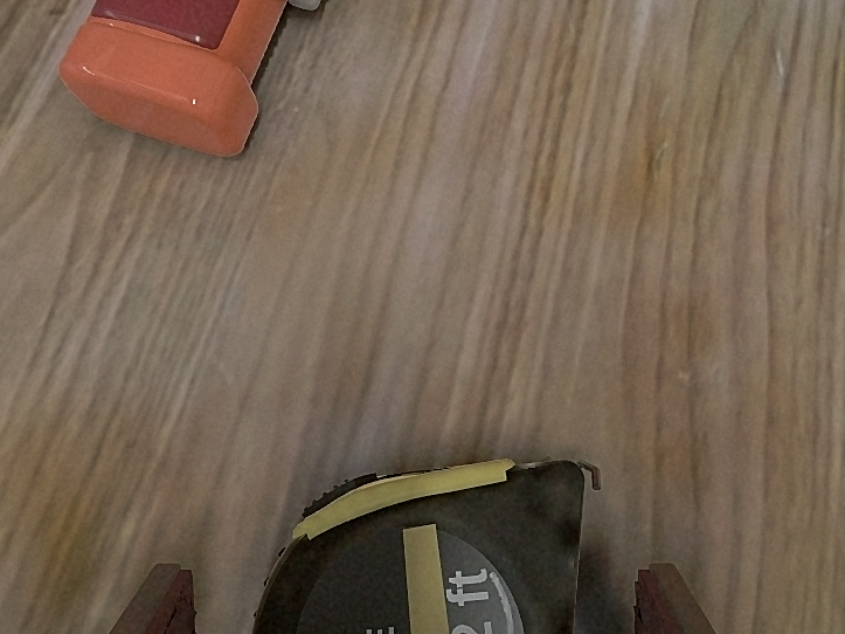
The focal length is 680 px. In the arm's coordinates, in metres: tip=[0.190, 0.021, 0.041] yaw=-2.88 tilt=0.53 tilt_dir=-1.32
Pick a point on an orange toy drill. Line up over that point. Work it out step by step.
Orange toy drill: pixel (171, 25)
Spot straight below the gripper: (416, 588)
Error right in the picture: about -0.064 m
Error up in the picture: about 0.133 m
Picture right, in the arm's axes = (cos(yaw), sin(yaw)) = (cos(-2.88), sin(-2.88)) = (-0.966, -0.259)
Picture up, in the arm's axes = (-sin(yaw), cos(yaw)) = (0.259, -0.966)
Move = error right * picture right + error up * picture up = -0.064 * (-0.966, -0.259) + 0.133 * (0.259, -0.966) = (0.096, -0.112) m
New position = tip + move = (0.190, 0.021) + (0.096, -0.112) = (0.286, -0.091) m
Distance to move = sqrt(0.096^2 + (-0.112)^2) = 0.148 m
Lined up to begin with (within 0.02 m)? 0.148 >= 0.02, so no
